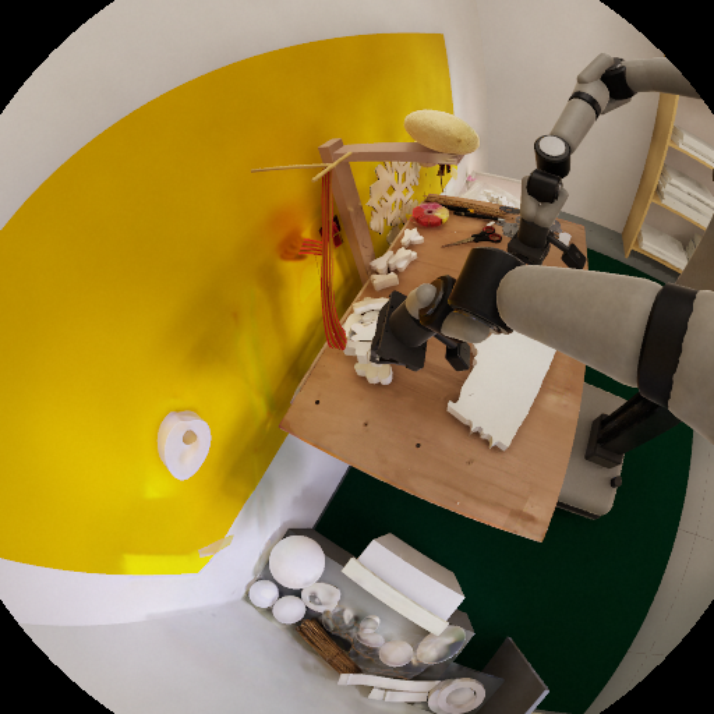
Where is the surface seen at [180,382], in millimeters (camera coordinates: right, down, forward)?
(-270, 40, 400)

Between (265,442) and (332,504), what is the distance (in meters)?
0.632

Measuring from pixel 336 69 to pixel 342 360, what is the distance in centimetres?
60.7

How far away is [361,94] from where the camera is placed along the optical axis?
0.483 meters

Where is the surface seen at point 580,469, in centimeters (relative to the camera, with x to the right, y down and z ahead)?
(77.2, 38.7, 77.1)

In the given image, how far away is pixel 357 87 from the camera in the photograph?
0.462m

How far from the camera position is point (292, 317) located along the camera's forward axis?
1.925 feet

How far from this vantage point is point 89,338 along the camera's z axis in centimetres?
25.4

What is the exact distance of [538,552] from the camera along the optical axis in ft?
2.656

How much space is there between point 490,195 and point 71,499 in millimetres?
1611

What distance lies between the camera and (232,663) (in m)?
0.414

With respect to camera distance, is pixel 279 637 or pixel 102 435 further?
pixel 279 637

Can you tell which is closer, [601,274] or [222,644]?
[601,274]

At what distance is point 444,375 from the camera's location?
1.665 feet

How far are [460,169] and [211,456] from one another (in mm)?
1582

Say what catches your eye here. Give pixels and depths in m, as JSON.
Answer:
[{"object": "white disc", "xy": [187, 452], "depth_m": 0.410}]

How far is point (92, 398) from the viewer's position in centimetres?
27.3
